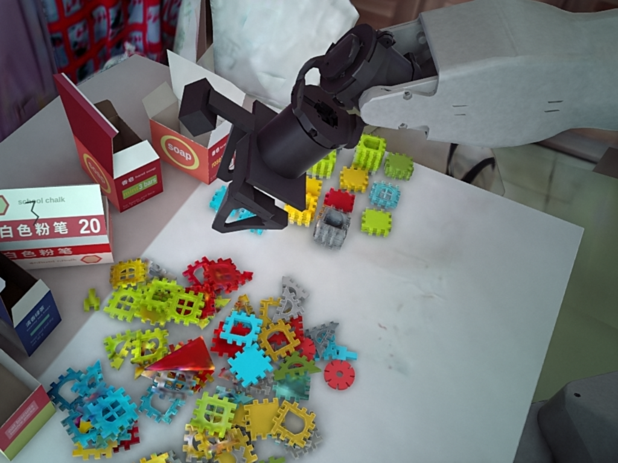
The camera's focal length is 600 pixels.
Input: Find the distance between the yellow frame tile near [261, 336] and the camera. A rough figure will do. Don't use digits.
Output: Eighty-five centimetres.
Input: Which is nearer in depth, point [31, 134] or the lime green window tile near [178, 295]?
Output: The lime green window tile near [178, 295].
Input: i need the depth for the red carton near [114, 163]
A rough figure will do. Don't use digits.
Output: Ninety-two centimetres.
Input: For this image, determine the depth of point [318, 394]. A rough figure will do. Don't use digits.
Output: Eighty-three centimetres.
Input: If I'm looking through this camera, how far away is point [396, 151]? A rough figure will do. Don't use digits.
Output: One hundred forty-five centimetres.
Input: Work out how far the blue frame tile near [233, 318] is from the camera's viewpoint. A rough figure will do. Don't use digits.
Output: Eighty-six centimetres.
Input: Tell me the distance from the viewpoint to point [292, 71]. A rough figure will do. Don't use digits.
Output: One hundred eighteen centimetres.
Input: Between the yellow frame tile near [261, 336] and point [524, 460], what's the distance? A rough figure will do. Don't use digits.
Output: Fifty-four centimetres.
